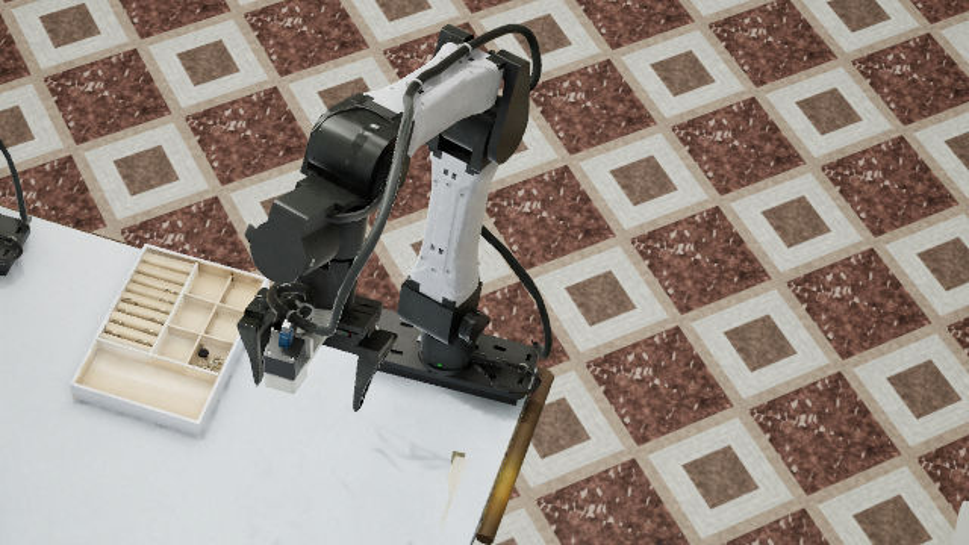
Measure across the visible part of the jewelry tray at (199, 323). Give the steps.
True size ~ 16.2 cm
Edges: (109, 310), (232, 366)
Apparent size = sqrt((232 - 109)**2 + (366 - 310)**2) = 135 px
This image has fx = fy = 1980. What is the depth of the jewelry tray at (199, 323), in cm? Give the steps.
Depth = focal length * true size / apparent size = 1980 * 16.2 / 135 = 237.6 cm
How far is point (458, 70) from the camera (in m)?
1.86
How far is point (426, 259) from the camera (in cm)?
209.0
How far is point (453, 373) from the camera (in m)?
2.23
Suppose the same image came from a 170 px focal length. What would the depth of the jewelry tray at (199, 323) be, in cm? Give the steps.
Depth = focal length * true size / apparent size = 170 * 16.2 / 135 = 20.4 cm
